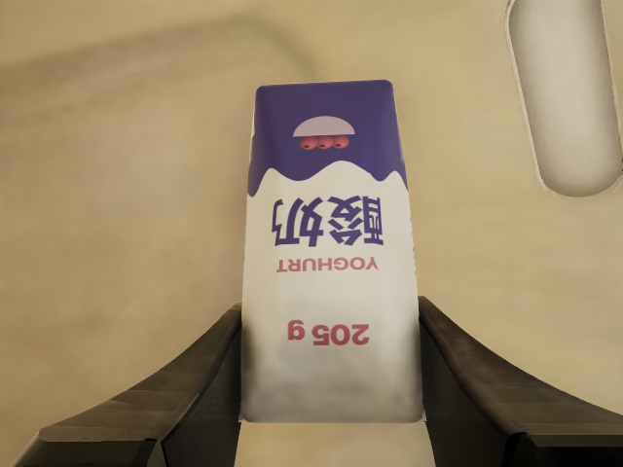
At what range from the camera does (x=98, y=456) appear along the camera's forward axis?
53 mm

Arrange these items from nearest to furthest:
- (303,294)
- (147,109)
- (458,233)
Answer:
(303,294) < (147,109) < (458,233)

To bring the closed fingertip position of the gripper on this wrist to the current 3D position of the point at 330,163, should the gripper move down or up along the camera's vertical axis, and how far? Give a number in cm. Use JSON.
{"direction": "up", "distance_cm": 4.9}

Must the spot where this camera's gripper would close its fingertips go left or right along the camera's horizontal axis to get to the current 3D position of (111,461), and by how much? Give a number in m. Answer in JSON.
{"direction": "left", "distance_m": 0.033}

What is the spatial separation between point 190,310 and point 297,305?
80mm

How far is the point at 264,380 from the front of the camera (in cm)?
9.4

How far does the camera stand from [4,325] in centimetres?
12.5

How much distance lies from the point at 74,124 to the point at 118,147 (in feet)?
0.050

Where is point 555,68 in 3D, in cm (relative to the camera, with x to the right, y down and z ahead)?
(8.9, -6.0, 14.0)

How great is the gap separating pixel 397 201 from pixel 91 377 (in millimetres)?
126

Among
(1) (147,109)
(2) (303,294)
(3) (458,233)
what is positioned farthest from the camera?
(3) (458,233)

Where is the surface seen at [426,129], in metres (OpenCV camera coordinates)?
(0.051, -0.045, 0.168)

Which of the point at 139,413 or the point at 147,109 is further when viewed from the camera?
the point at 147,109

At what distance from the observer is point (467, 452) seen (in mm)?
70

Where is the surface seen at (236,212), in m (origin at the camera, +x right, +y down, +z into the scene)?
(-0.034, -0.009, 0.171)

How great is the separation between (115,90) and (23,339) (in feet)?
0.305

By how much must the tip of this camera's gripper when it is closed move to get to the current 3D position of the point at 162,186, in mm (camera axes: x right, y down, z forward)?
(-65, -48, 27)

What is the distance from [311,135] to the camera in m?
0.113

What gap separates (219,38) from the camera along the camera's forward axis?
6.49 inches

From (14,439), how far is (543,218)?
206mm

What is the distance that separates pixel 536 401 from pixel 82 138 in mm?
153

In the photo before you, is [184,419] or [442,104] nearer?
[184,419]

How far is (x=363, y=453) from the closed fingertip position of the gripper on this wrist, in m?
0.048

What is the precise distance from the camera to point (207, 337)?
0.099 metres

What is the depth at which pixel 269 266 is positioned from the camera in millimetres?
104

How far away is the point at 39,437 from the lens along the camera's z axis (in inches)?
2.29

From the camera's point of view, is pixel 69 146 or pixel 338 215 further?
pixel 69 146
